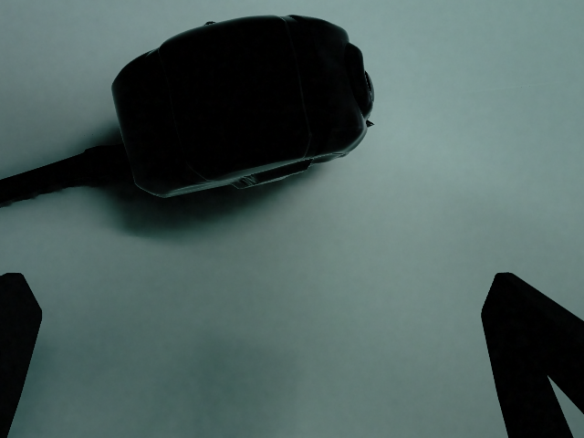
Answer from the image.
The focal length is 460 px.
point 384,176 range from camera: 234 millimetres.
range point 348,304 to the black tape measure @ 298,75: 130 millimetres.
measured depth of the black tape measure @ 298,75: 127 millimetres.
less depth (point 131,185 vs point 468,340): Point 131,185.
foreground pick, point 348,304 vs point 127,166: Point 127,166.
